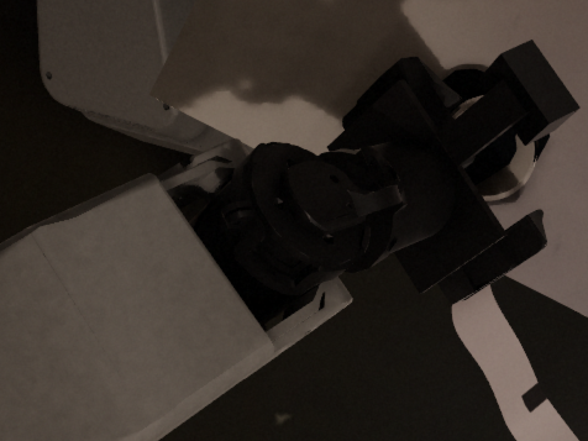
Which is closer to the camera if you compare the point at [66, 79] and the point at [470, 75]?
Answer: point at [470, 75]
What's the range from the camera to the point at [530, 110] (centimetres)? Just the number.
Answer: 44.6
Based on this photo, what's the distance between the point at [470, 75] and the point at [530, 110] (centimetres)? Just the number.
Answer: 17.4
